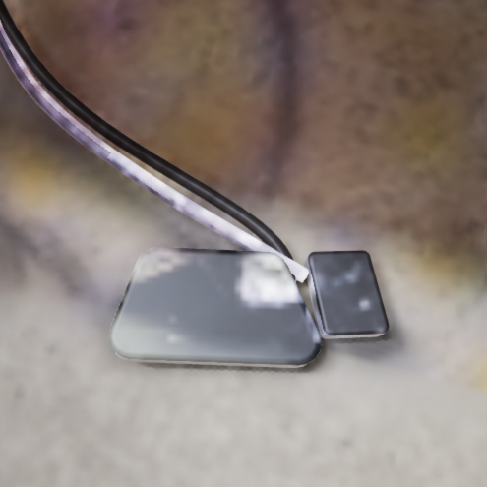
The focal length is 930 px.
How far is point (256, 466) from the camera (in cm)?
50.1
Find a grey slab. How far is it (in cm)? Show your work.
Location: (153, 311)
Opposite edges: (120, 303), (308, 310)
Apparent size = sqrt((308 - 120)^2 + (310 - 303)^2) = 188 px
Real size: about 9.9 cm
Distance = focal length * real size / apparent size = 930 * 9.9 / 188 = 49.0 cm
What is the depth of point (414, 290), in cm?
51.6
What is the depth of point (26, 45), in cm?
52.7
